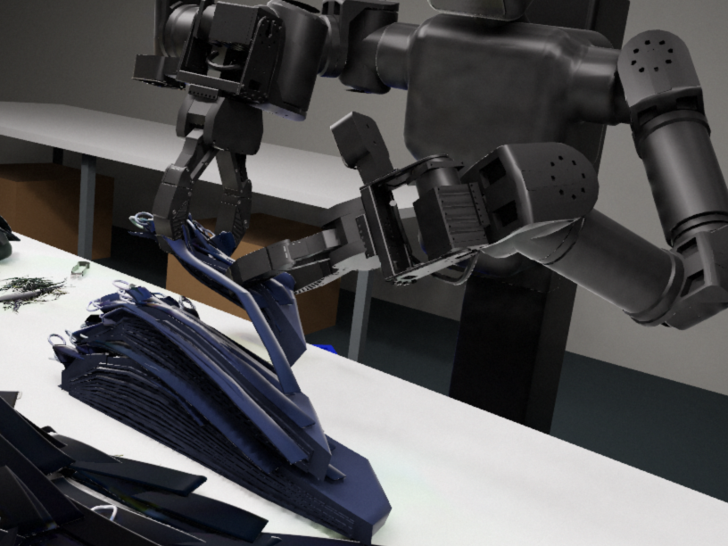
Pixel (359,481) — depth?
About 814 millimetres
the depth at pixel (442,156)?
About 783 millimetres
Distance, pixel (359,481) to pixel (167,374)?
About 239 millimetres
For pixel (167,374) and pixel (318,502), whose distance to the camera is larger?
Pixel (167,374)
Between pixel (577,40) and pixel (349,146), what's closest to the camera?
Pixel (349,146)
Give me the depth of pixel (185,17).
About 1072 millimetres
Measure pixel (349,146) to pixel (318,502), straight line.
About 336 millimetres
